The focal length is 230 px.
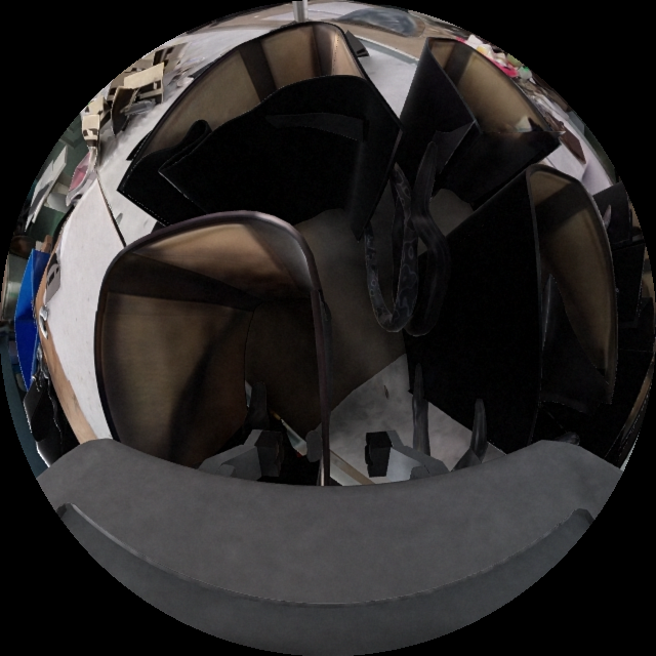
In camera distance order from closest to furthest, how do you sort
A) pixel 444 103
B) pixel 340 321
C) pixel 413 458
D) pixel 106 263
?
pixel 413 458, pixel 444 103, pixel 340 321, pixel 106 263

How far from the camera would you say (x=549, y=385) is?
0.125m

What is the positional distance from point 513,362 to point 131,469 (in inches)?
6.92

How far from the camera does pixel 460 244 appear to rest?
13.2cm

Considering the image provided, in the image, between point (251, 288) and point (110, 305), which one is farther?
point (251, 288)

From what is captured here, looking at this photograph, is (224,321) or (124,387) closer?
(124,387)

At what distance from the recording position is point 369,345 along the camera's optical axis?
0.969 feet

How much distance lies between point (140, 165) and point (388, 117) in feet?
0.504

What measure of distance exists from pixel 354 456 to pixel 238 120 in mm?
396

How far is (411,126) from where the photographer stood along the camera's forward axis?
16.9 cm

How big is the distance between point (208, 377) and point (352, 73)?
11.69 inches

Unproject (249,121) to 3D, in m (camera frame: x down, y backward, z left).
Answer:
(-0.142, -0.103, 0.054)

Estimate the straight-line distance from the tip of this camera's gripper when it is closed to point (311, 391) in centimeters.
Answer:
19.3

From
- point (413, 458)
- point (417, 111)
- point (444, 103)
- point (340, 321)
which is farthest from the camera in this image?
point (340, 321)

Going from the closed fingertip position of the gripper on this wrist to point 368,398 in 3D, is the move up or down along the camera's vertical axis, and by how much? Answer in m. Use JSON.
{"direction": "down", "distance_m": 0.037}

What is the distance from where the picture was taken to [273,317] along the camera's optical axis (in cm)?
29.6

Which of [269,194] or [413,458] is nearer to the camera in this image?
[413,458]

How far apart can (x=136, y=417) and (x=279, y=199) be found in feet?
0.795

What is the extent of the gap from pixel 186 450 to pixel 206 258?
0.156 m

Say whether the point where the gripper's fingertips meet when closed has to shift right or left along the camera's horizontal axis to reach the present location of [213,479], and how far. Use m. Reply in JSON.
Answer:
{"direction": "left", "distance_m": 0.033}

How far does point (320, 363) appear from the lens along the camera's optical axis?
0.072 metres

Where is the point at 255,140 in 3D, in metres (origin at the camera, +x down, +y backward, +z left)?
(-0.141, -0.124, 0.055)

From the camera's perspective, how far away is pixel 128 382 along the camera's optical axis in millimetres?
97

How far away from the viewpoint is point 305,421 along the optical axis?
297 millimetres

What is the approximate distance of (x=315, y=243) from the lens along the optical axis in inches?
11.62

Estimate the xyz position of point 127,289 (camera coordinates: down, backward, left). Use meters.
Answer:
(-0.020, -0.086, 0.107)

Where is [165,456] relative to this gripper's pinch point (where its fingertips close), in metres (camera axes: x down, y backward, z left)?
(0.037, -0.013, 0.119)
